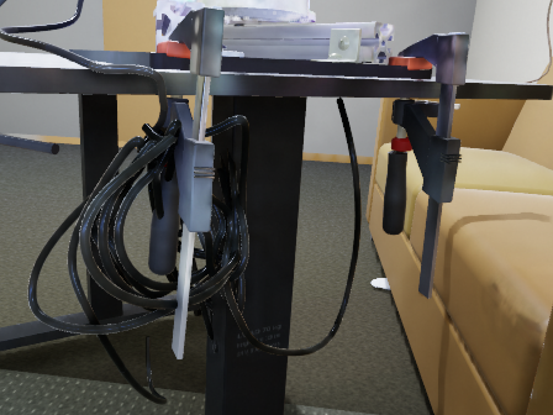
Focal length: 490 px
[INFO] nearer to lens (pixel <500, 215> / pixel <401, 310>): Pixel <500, 215>.
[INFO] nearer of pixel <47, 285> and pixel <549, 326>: Pixel <549, 326>.
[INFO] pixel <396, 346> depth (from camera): 1.4 metres.
